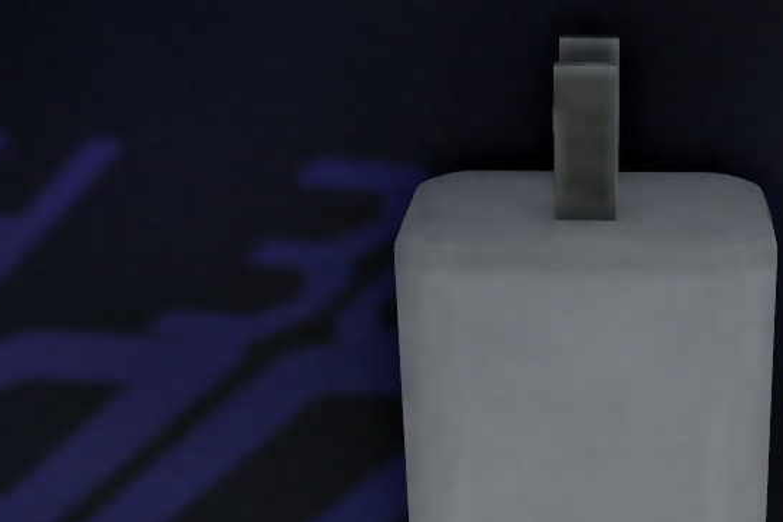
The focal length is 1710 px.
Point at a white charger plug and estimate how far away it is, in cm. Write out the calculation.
Location: (552, 349)
Opposite edges: (400, 362), (772, 362)
Apparent span = 772 - 400 = 372 px
Physical span ≈ 3.9 cm
Distance = focal length × physical span / apparent span = 1710 × 3.9 / 372 = 17.9 cm
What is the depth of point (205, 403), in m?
0.207
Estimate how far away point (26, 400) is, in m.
0.207
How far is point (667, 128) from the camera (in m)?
0.193
